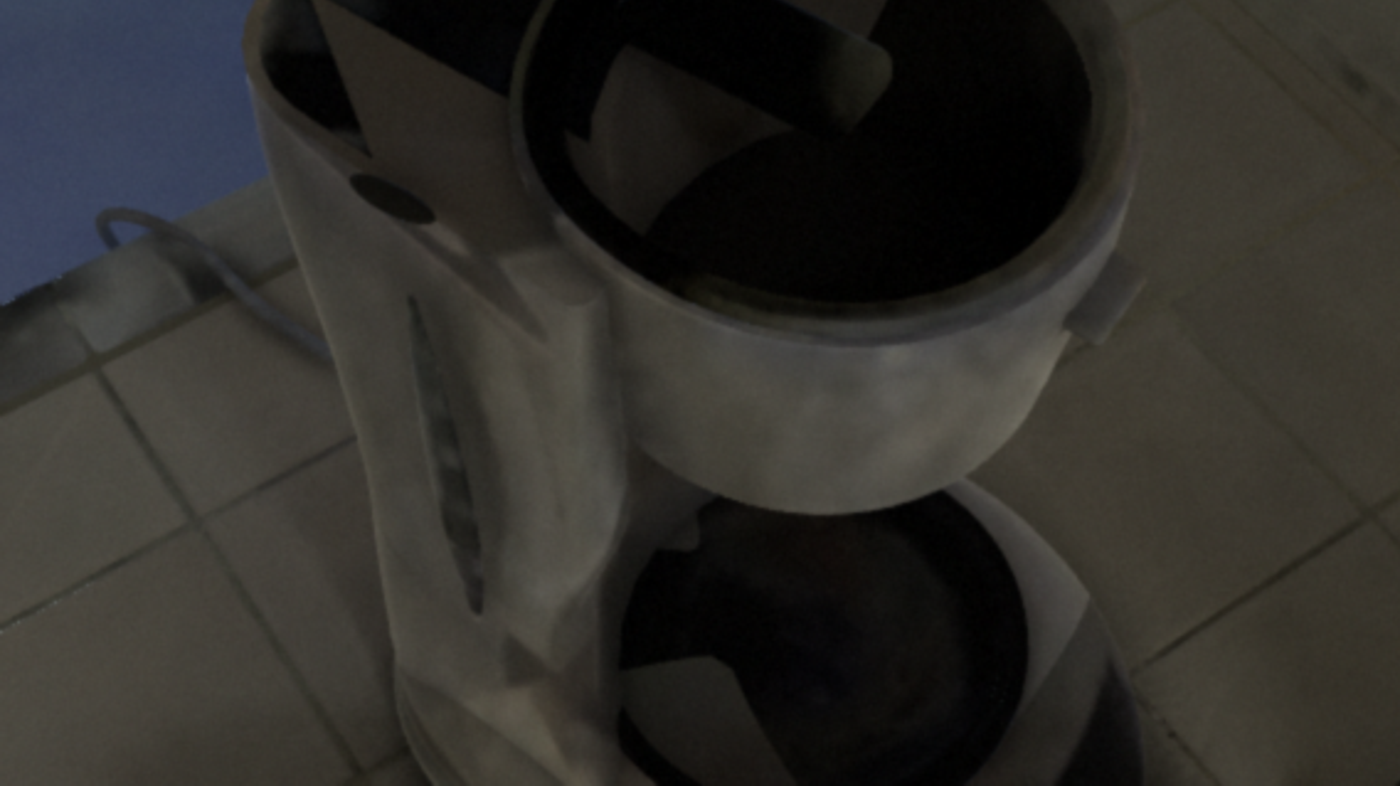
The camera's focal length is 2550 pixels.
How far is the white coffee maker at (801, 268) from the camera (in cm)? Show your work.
Physical span ~ 20.8 cm
Opposite edges: (303, 268), (1146, 268)
Span in pixels = 1146 - 303 = 843 px
Depth = focal length * physical span / span in pixels = 2550 * 20.8 / 843 = 62.9 cm
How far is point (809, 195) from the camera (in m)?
0.68
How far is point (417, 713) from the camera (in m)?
0.79
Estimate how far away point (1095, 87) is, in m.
0.60
